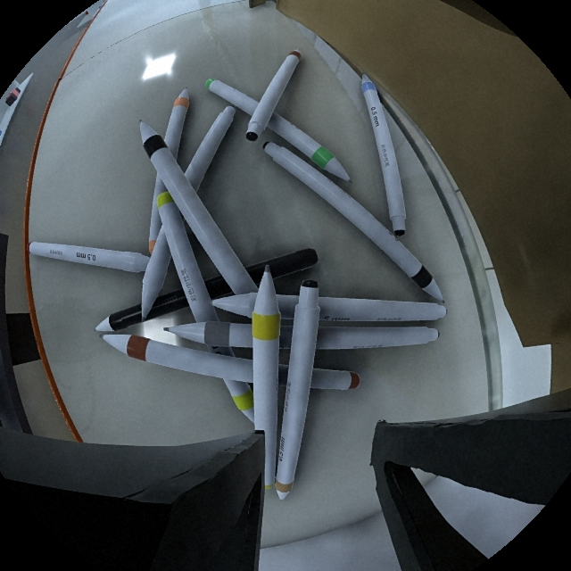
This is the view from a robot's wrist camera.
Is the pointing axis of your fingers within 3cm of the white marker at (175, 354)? no
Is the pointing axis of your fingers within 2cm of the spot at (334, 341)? no
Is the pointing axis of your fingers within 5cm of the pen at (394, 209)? no
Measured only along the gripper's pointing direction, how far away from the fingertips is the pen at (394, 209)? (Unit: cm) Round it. 5cm
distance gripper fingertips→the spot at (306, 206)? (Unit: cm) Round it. 11cm
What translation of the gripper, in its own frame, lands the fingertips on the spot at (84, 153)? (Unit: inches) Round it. 7in to the left, 6in up and 2in forward
